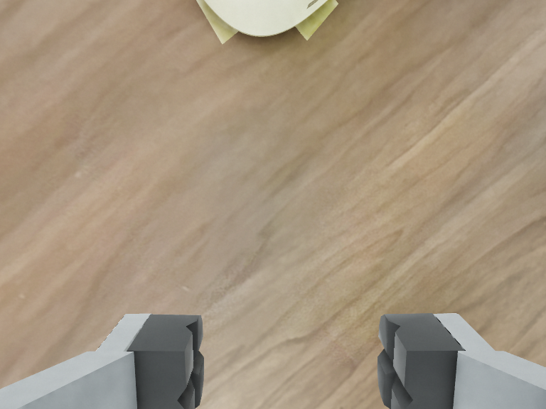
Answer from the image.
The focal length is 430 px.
How far across, left or right, is the surface at (x=210, y=333) from the jaws? Answer: Maybe 0.054 m to the left.
What's the fingertip-to-target distance if the target is the surface at (x=174, y=307)? Answer: It's 0.270 m.
in my own camera frame should I move up or down so I'm pointing straight at the surface at (x=317, y=42) Answer: Up from the camera's view.
